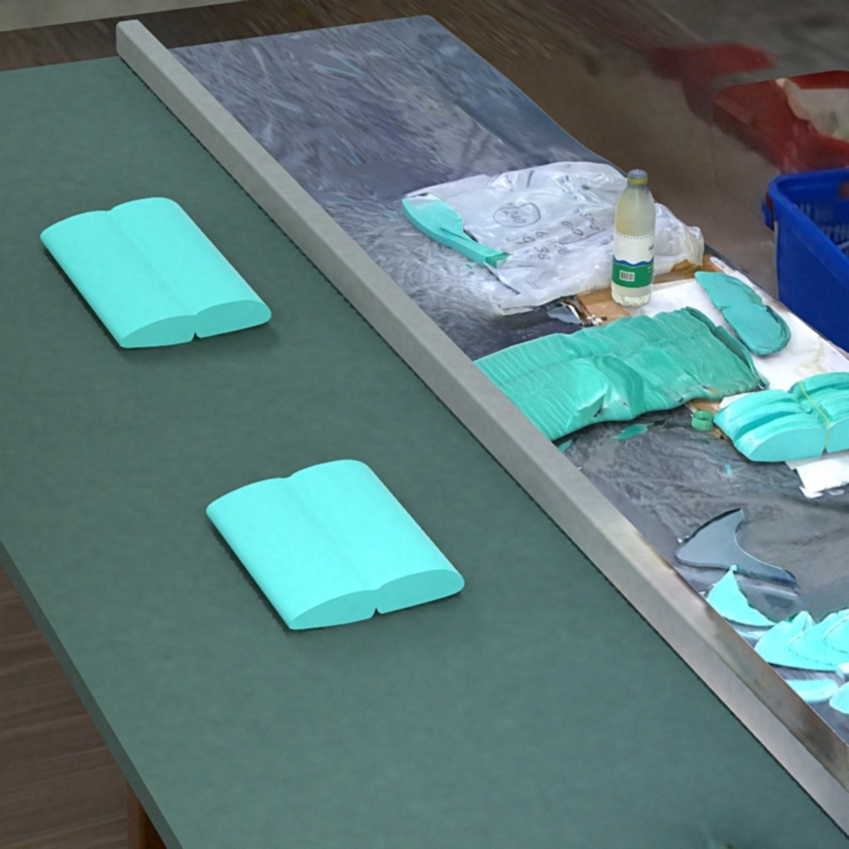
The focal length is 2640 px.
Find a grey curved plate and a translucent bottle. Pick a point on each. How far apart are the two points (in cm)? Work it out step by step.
Grey curved plate: pixel (704, 550), depth ≈ 356.1 cm
Translucent bottle: pixel (632, 290), depth ≈ 415.5 cm
Difference across the image ≈ 38.4 cm
Depth difference = 415.5 − 356.1 = 59.4 cm
Distance = √(difference across the image² + depth difference²) = √(38.4² + 59.4²) = 70.7 cm
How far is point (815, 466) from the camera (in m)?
3.750
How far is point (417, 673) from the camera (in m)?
3.302
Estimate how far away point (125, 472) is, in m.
3.706
